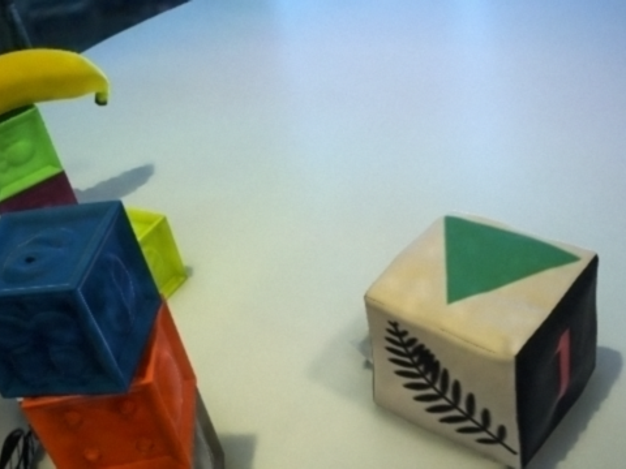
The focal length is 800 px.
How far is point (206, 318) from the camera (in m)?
0.498
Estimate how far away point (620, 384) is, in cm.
38.4
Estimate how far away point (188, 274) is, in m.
0.541
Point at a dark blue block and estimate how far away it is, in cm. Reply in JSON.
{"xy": [69, 304], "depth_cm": 28.1}
